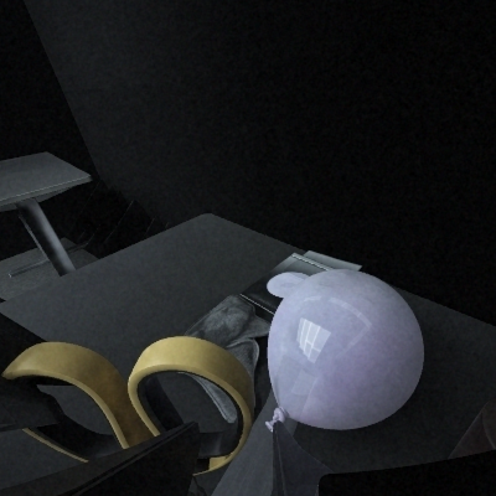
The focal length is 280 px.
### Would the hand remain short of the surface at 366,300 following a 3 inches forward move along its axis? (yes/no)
Yes

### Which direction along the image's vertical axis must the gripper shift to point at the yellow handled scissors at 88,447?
Down

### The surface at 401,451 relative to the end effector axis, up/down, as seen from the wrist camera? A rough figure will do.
8 inches down

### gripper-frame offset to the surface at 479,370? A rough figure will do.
11 inches right, then 7 inches down, then 9 inches forward

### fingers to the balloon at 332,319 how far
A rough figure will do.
7 inches

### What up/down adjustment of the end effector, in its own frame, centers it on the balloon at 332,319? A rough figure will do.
2 inches down

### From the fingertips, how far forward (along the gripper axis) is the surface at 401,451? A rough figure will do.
5 inches

